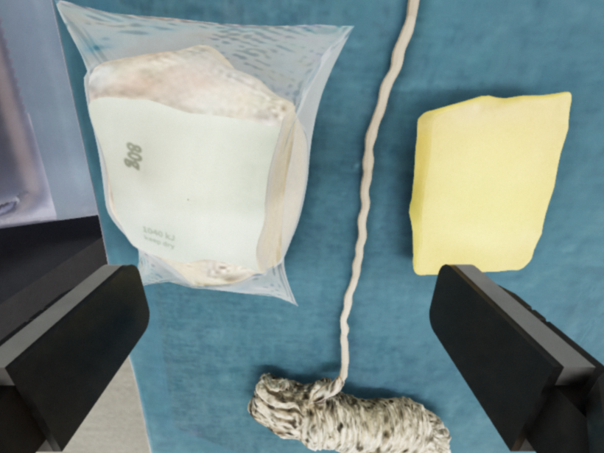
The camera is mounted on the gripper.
What is the depth value of the beige cord at (348, 299) in mm? Answer: The camera sees the beige cord at (348, 299) at a depth of 200 millimeters.
i need the depth for pixel (492, 215)
(in mm) Answer: The distance from the camera to pixel (492, 215) is 154 millimeters.
How much distance lies between the beige cord at (348, 299) and the yellow block at (468, 144), point to point in mm? Answer: Measured in 3D, the distance from the beige cord at (348, 299) to the yellow block at (468, 144) is 118 millimeters.
At what distance from the camera does pixel (510, 178) appear in mm? Answer: The estimated depth of pixel (510, 178) from the camera is 146 millimeters.
So how far away from us is pixel (7, 325) in this picture in mm? Answer: Along the camera's viewing axis, pixel (7, 325) is 271 millimeters out.
Work out how far pixel (538, 227) is from pixel (462, 245). (in mm) Answer: The 3D distance between pixel (538, 227) and pixel (462, 245) comes to 39 millimeters.
Which of the yellow block at (468, 144) or pixel (462, 245) is the shorter distance from the camera? Answer: Of the two, the yellow block at (468, 144) and pixel (462, 245), the one nearest the camera is the yellow block at (468, 144).
I want to know how far pixel (247, 211) is from pixel (290, 410). (in mm) Answer: The distance of pixel (247, 211) from pixel (290, 410) is about 170 millimeters.
